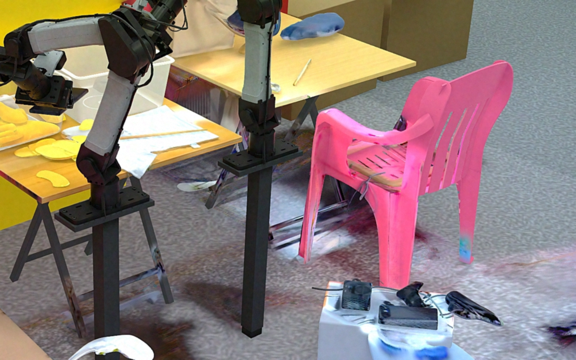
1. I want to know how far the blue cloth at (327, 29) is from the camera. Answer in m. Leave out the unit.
3.48
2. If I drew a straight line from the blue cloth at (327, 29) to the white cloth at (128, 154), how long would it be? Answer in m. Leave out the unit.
0.99
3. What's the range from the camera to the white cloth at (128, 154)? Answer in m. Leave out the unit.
2.75
